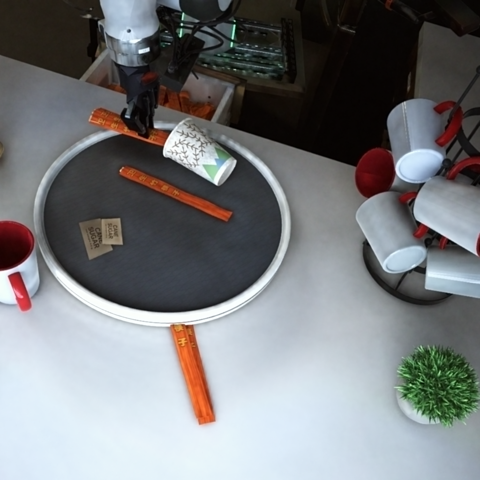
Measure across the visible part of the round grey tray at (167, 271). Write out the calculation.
Actual size ≈ 45.3 cm
Edge pixels: (35, 229), (290, 223)
Apparent size = √((290 − 35)² + (229 − 223)²) = 255 px
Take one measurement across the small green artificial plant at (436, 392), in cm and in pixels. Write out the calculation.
Actual size ≈ 11.1 cm
Edge pixels: (431, 423), (444, 349)
Apparent size = √((444 − 431)² + (423 − 349)²) = 75 px
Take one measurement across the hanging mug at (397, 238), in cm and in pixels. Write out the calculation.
Actual size ≈ 13.5 cm
Edge pixels: (383, 192), (407, 270)
Apparent size = √((407 − 383)² + (270 − 192)²) = 82 px
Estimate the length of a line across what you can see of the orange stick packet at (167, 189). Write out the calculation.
Actual size ≈ 22.8 cm
Edge pixels: (120, 169), (230, 217)
Apparent size = √((230 − 120)² + (217 − 169)²) = 120 px
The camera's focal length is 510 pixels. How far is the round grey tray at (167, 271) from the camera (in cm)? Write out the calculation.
Depth = focal length × actual size / apparent size = 510 × 45.3 / 255 = 90.6 cm
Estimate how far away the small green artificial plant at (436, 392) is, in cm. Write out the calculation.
Depth = focal length × actual size / apparent size = 510 × 11.1 / 75 = 75.5 cm
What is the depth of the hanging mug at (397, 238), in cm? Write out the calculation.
Depth = focal length × actual size / apparent size = 510 × 13.5 / 82 = 84.0 cm
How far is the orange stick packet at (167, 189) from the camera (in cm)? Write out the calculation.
Depth = focal length × actual size / apparent size = 510 × 22.8 / 120 = 96.9 cm
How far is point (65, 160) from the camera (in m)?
0.963
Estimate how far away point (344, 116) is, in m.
2.064
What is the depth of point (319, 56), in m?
2.129
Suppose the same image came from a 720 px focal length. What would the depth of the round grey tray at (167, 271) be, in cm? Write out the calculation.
Depth = focal length × actual size / apparent size = 720 × 45.3 / 255 = 127.9 cm
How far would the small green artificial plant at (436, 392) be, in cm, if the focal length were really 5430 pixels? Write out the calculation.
Depth = focal length × actual size / apparent size = 5430 × 11.1 / 75 = 803.6 cm
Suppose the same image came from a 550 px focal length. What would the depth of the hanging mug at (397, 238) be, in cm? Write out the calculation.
Depth = focal length × actual size / apparent size = 550 × 13.5 / 82 = 90.5 cm
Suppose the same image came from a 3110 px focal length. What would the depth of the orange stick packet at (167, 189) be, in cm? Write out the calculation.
Depth = focal length × actual size / apparent size = 3110 × 22.8 / 120 = 590.9 cm
